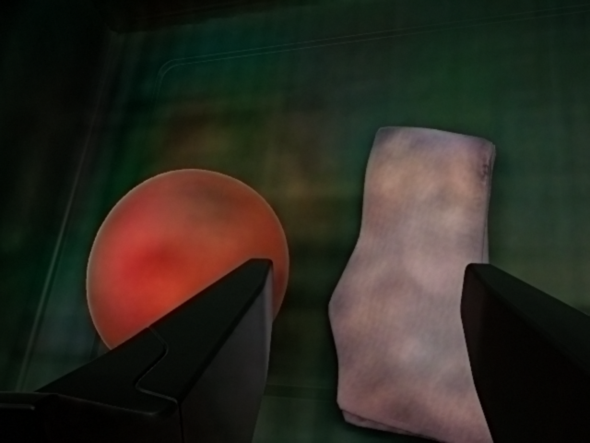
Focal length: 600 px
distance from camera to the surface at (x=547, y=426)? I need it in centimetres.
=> 7.4 centimetres
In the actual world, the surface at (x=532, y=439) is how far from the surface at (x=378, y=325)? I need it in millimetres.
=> 128 millimetres
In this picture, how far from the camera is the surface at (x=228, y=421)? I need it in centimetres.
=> 7.7 centimetres
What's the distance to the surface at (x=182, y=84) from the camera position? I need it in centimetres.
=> 28.8 centimetres
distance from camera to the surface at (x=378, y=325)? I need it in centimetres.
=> 20.6 centimetres
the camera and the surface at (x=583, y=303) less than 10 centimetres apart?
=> nope
